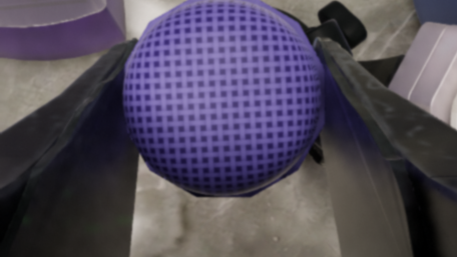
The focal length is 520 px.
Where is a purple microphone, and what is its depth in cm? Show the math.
Pixel: (231, 117)
Edge pixels: (123, 96), (325, 96)
Size in the image = 325 - 123 = 202 px
Real size ≈ 4.2 cm
Depth = focal length * real size / size in the image = 520 * 4.2 / 202 = 10.8 cm
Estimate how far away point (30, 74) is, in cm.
36.8
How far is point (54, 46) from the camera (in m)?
0.343
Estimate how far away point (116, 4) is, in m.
0.349
